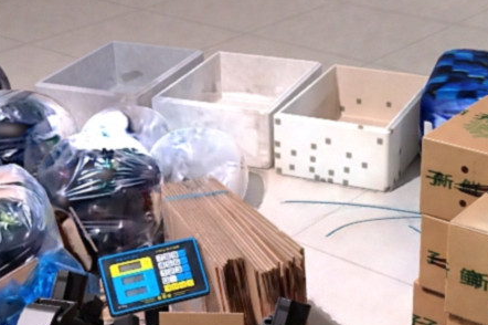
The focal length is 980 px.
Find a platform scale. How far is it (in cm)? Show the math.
Location: (124, 290)
Opposite edges: (107, 301), (206, 277)
Size in the image = √((206 - 107)² + (301 - 277)²) = 102 px
Actual size ≈ 23.6 cm
Distance = focal length × actual size / size in the image = 980 × 23.6 / 102 = 226.7 cm
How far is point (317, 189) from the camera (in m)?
3.489
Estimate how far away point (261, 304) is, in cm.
228.5
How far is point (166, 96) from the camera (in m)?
3.767
